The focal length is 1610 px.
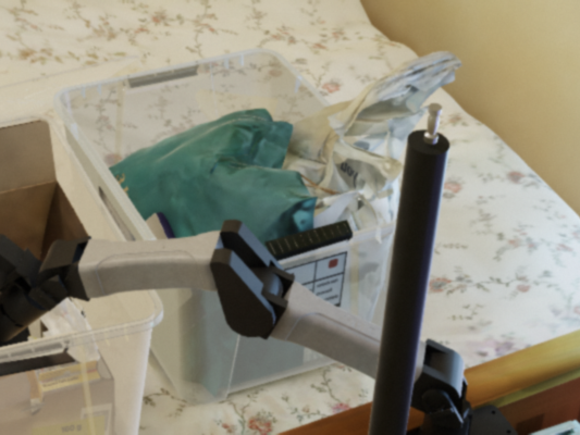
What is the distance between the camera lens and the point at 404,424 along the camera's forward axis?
1585 millimetres

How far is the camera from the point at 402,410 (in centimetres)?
156.8

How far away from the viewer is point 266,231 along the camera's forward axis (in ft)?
7.211

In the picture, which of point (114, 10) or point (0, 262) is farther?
point (114, 10)

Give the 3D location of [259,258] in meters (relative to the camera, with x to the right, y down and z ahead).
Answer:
(-0.039, 0.052, 2.045)

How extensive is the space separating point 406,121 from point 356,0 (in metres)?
0.903

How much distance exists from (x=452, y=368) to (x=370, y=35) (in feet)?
4.017

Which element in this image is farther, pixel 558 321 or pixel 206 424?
pixel 558 321

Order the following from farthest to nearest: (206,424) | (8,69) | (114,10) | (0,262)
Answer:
1. (114,10)
2. (8,69)
3. (206,424)
4. (0,262)

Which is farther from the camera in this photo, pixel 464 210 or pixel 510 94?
pixel 510 94

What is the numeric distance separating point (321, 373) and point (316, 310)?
12.67 inches

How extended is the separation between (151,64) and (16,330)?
3.201ft

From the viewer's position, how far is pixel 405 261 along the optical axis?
1455 mm

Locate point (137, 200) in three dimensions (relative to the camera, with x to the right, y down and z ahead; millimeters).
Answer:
(-224, -25, 2364)

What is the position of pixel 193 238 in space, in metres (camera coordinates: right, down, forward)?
(-0.122, 0.027, 2.036)

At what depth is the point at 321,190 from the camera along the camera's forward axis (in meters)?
2.348

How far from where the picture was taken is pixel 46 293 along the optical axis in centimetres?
206.1

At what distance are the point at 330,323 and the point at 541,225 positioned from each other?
2.371 ft

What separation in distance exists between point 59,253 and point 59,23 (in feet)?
3.617

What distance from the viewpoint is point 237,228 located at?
80.06 inches

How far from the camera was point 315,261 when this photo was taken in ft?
7.317

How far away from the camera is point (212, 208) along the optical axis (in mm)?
2255

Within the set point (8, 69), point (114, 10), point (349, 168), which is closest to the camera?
point (349, 168)
